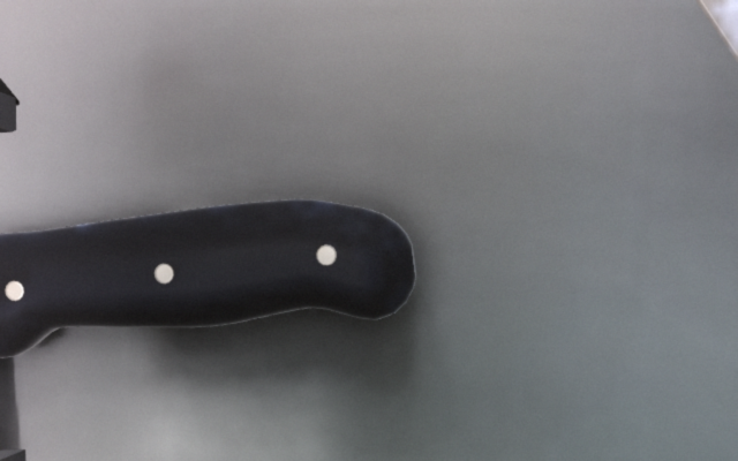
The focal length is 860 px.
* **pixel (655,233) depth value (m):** 0.22
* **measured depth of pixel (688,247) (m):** 0.22
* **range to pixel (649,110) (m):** 0.22
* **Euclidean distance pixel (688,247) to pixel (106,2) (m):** 0.17
